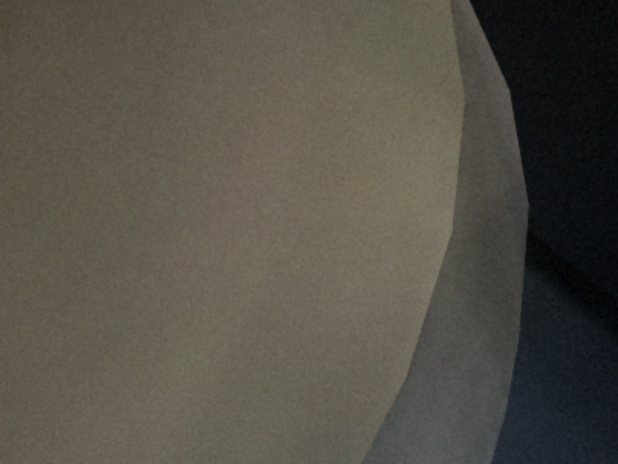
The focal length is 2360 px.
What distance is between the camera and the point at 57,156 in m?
0.297

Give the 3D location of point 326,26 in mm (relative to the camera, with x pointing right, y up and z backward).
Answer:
(2, 27, -309)

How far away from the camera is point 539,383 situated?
0.877 m

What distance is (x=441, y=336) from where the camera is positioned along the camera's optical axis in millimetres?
298

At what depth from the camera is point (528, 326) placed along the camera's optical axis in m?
0.891

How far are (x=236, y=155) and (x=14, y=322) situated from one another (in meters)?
0.035

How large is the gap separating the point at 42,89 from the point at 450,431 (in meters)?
0.068

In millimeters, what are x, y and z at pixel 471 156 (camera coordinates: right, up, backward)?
(22, 10, -311)

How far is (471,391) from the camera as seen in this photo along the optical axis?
0.308 meters

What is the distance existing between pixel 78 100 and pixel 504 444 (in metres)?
0.580

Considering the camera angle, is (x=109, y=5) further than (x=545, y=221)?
No

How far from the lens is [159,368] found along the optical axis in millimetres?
279

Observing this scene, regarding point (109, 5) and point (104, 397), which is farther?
point (109, 5)

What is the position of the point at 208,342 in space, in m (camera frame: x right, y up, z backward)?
(-0.012, -0.013, -0.280)

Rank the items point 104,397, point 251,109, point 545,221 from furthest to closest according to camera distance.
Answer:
point 545,221 → point 251,109 → point 104,397

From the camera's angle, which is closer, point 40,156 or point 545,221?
point 40,156

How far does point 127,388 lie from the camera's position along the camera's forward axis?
0.910 ft

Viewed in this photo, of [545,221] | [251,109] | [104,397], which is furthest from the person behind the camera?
[545,221]

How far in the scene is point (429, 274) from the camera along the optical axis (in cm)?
29.6

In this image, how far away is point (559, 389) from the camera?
87.5 cm

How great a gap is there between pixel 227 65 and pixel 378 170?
0.079 ft
